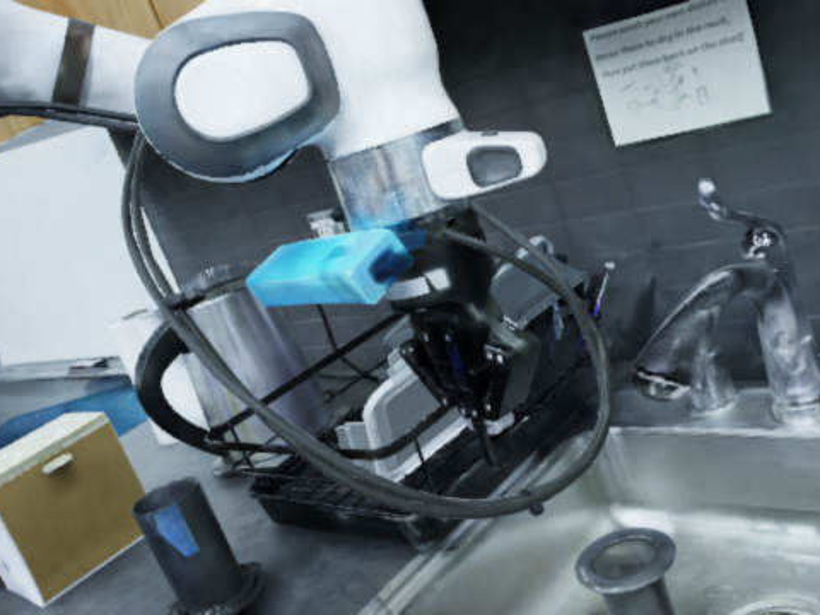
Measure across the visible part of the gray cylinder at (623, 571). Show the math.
Actual span: about 7.6 cm
Edges: (574, 571), (666, 571)
Span in the image = 666 - 574 = 92 px
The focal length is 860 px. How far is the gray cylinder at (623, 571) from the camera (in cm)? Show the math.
Depth = focal length * actual span / span in the image = 860 * 7.6 / 92 = 71.0 cm
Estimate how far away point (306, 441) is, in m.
0.388
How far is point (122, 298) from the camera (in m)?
2.087
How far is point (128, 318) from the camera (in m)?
1.334
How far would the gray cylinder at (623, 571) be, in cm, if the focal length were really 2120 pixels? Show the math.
Depth = focal length * actual span / span in the image = 2120 * 7.6 / 92 = 175.1 cm
